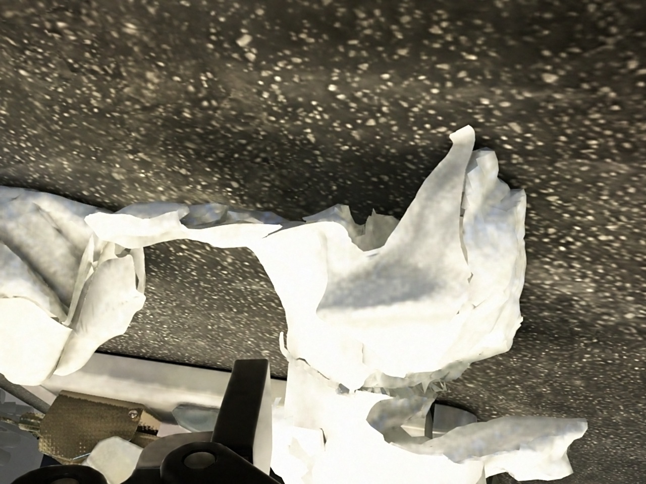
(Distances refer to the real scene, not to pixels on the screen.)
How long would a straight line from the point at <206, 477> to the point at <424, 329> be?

About 11.2 cm

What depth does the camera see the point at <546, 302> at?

About 30.1 cm

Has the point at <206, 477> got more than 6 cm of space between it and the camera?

Yes

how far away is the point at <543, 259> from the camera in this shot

About 27.2 cm

